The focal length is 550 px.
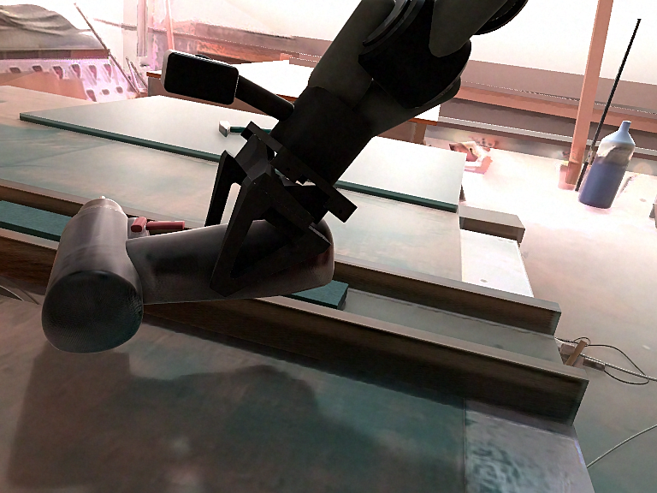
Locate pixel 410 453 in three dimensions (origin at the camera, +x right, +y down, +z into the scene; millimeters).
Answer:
(55, 139, 371)

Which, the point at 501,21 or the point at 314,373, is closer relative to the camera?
the point at 501,21

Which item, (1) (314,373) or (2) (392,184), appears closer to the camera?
(1) (314,373)

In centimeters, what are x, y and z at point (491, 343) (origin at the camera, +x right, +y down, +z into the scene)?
(14.6, 8.7, 49.6)

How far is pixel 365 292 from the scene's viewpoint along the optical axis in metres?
0.557

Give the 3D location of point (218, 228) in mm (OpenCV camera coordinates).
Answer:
(-78, -12, 383)

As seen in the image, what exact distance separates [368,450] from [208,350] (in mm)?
157

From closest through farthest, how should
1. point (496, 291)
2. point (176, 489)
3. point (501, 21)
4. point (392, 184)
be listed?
1. point (176, 489)
2. point (501, 21)
3. point (496, 291)
4. point (392, 184)

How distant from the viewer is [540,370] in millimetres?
418

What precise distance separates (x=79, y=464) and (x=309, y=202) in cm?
21.4

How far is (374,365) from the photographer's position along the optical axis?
44.9 cm

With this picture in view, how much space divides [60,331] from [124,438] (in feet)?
0.274

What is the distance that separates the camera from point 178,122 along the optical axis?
1241mm

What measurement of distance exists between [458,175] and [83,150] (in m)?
0.731

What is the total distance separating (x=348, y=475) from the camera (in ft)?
1.127

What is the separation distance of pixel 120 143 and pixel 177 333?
0.703 metres

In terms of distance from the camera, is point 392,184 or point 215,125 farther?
point 215,125

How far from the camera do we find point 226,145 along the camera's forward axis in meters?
1.097

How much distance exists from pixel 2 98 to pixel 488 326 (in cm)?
129.3

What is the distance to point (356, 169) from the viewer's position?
3.472 feet

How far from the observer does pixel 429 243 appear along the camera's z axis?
0.771 metres

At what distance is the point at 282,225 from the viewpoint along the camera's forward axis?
1.128ft

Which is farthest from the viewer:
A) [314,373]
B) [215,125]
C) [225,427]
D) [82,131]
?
[215,125]
